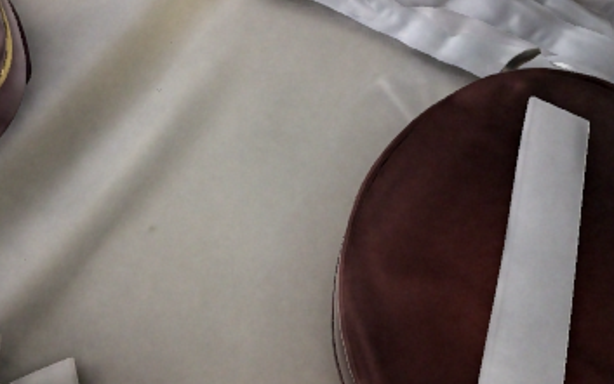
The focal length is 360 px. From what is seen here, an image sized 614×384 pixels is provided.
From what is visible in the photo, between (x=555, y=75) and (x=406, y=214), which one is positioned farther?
(x=555, y=75)

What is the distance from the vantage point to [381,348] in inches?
5.65

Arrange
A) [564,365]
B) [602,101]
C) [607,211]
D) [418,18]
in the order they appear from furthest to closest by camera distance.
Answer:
[418,18], [602,101], [607,211], [564,365]

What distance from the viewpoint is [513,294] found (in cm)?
14.8

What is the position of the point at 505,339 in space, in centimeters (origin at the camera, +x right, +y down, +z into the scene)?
(7.7, 5.8, 14.1)

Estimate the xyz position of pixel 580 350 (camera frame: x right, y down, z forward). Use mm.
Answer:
(108, 63, 144)

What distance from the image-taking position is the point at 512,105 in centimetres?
19.3

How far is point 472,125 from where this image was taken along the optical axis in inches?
7.41

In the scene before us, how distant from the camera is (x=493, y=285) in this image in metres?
0.152

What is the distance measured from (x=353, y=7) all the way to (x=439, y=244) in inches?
9.37

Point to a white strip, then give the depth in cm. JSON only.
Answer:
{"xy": [533, 301], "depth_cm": 14.7}

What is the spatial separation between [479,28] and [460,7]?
2.6 centimetres

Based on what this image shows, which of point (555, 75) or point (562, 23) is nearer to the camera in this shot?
point (555, 75)

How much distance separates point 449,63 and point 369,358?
0.240 meters

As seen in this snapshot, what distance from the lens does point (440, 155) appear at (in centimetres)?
18.1

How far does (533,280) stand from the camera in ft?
0.492

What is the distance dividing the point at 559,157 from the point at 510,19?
19.4 cm

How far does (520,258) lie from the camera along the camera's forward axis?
0.504ft
